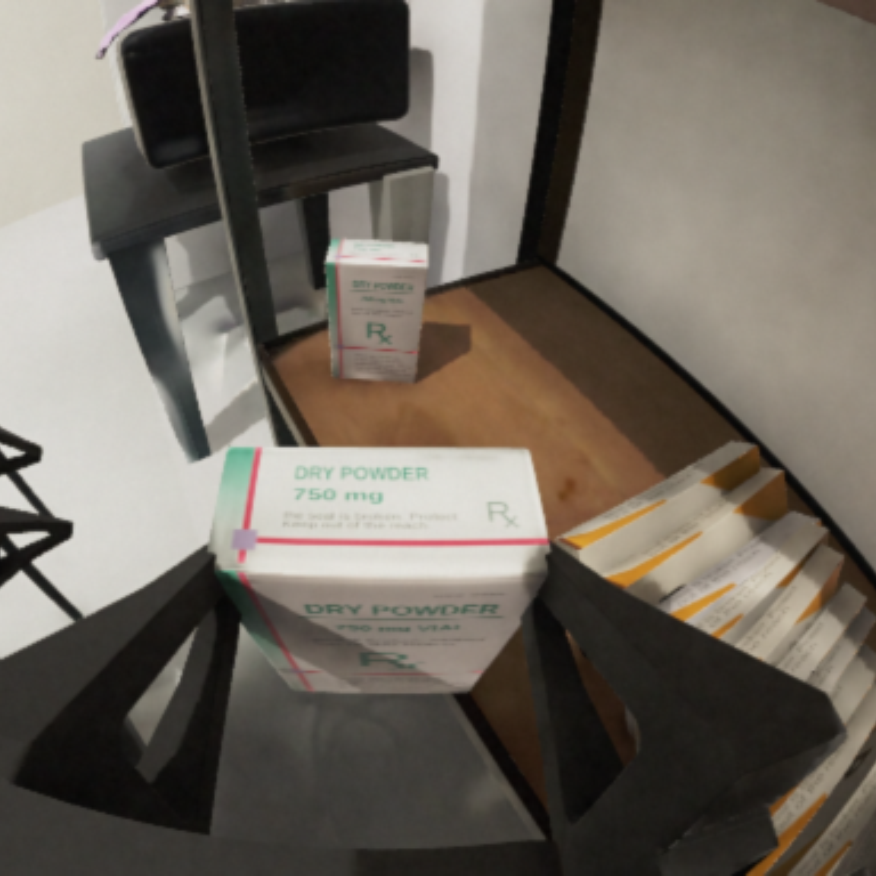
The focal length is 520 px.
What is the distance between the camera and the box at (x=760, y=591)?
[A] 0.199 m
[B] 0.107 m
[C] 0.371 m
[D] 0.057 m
[A] 0.199 m

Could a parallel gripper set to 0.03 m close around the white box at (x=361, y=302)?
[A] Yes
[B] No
[B] No

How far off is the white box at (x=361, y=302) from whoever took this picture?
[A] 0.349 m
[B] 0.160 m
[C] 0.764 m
[A] 0.349 m

